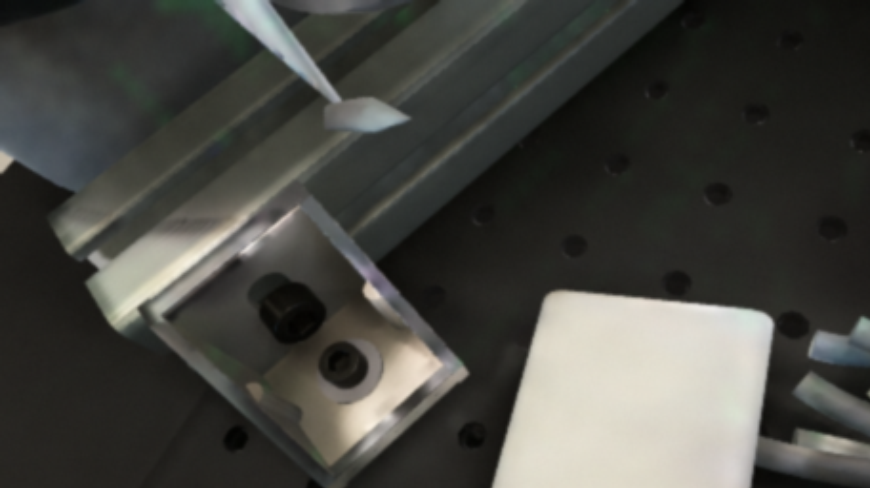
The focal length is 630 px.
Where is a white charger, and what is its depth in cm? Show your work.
Location: (594, 405)
Opposite edges: (515, 405), (757, 446)
Span in the image = sqrt((757 - 515)^2 + (446 - 405)^2) = 245 px
True span ≈ 4.2 cm
Distance from the camera = focal length * true span / span in the image = 630 * 4.2 / 245 = 10.8 cm
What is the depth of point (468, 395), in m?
0.14
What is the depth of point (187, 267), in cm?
12.2
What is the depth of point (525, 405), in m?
0.12
